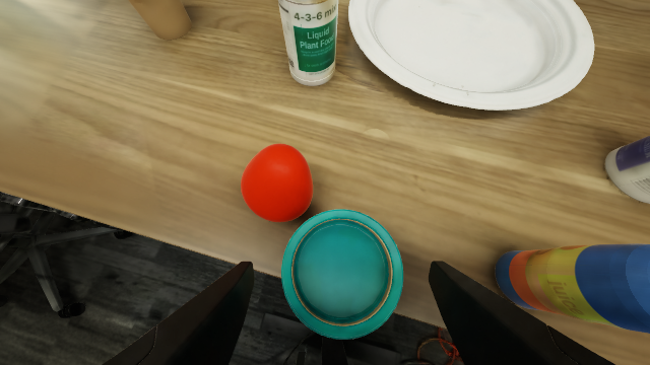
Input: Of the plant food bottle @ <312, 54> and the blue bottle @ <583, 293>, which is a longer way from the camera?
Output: Of the plant food bottle @ <312, 54> and the blue bottle @ <583, 293>, the one sitting further away is the plant food bottle.
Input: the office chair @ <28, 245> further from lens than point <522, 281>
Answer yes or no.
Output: yes
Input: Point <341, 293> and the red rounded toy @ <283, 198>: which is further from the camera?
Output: Of the pair point <341, 293> and the red rounded toy @ <283, 198>, the one farther out is the red rounded toy @ <283, 198>.
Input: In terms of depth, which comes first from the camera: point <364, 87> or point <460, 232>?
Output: Out of point <364, 87> and point <460, 232>, closest to the camera is point <460, 232>.
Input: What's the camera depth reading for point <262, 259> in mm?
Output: The image puts point <262, 259> at a depth of 145 mm.
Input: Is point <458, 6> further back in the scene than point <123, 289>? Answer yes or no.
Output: no
